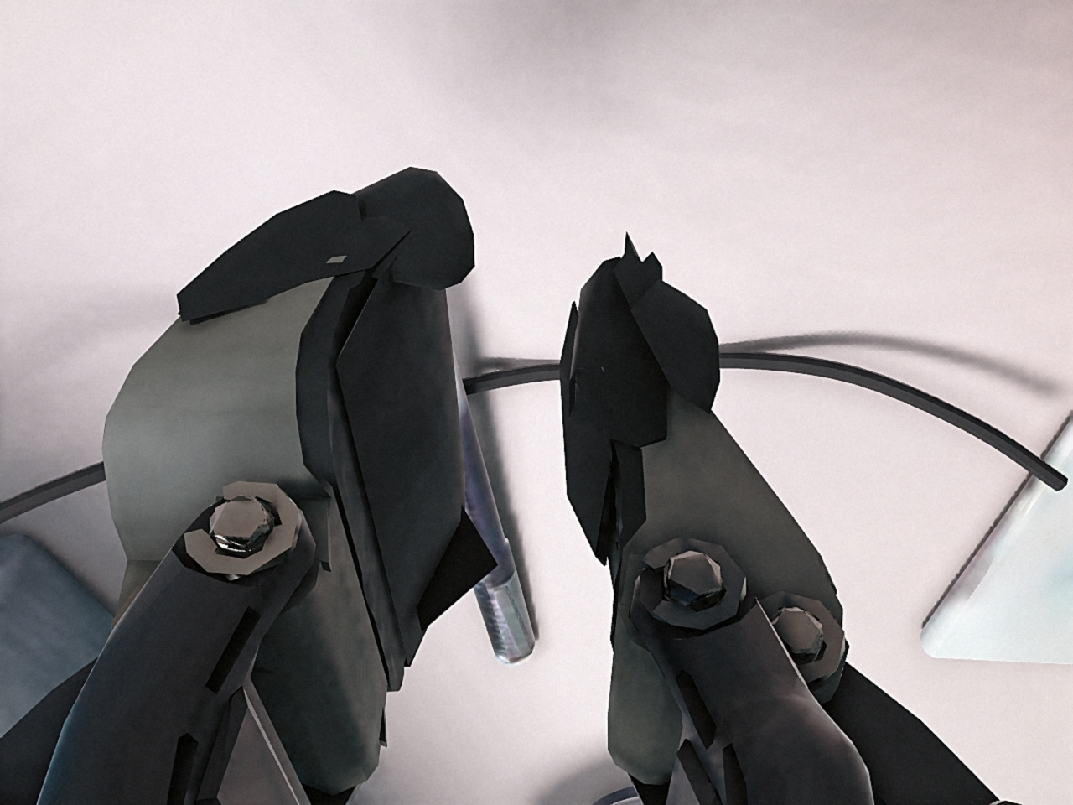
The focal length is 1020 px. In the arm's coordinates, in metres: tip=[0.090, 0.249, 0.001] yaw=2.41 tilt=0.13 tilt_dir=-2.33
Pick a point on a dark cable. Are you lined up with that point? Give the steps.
Dark cable: at (971, 424)
Where the gripper would land: (538, 72)
Offset right in the image: about 0.090 m
Offset up in the image: about -0.069 m
Image right, in the arm's axes = (cos(yaw), sin(yaw)) = (cos(2.41), sin(2.41)) = (-0.744, 0.668)
Image up, in the arm's axes = (-sin(yaw), cos(yaw)) = (-0.668, -0.744)
Move = offset right * image right + offset up * image up = 0.090 * (-0.744, 0.668) + (-0.069) * (-0.668, -0.744) = (-0.021, 0.111) m
New position = tip + move = (0.090, 0.249) + (-0.021, 0.111) = (0.069, 0.360) m
Length of the move = sqrt((-0.021)^2 + 0.111^2) = 0.113 m
Lined up (within 0.02 m)? 0.113 >= 0.02, so no
